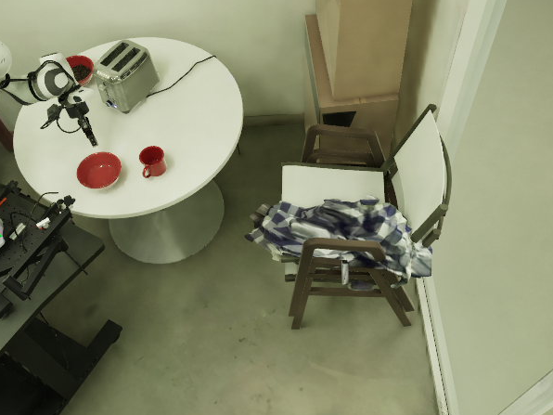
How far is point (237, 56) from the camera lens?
282.8 cm

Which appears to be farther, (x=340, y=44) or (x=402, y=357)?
(x=402, y=357)

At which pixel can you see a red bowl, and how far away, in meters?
(89,170), 2.228 meters

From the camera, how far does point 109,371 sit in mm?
2598

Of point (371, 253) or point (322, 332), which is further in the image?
point (322, 332)

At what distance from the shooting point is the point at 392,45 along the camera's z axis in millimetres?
2117

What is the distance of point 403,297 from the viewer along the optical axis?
92.84 inches

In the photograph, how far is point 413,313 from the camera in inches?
104.43

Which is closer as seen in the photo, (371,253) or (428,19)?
(371,253)

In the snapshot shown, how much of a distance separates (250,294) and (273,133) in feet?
3.162

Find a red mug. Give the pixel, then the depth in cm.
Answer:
(156, 153), 221.7 cm

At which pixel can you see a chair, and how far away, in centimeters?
(315,185), 235.8 centimeters

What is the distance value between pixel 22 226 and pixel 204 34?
48.21 inches

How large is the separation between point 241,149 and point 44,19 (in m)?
1.144

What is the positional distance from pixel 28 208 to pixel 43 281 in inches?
12.87

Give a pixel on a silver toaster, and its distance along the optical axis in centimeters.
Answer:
(127, 70), 225.4 centimeters

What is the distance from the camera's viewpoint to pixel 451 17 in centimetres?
188.9

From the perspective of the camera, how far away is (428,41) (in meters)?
2.212

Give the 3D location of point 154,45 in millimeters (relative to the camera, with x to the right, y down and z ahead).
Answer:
(-535, -713, 2587)

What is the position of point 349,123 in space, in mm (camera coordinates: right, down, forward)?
(302, -350, 2422)

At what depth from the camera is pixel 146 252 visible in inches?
113.20
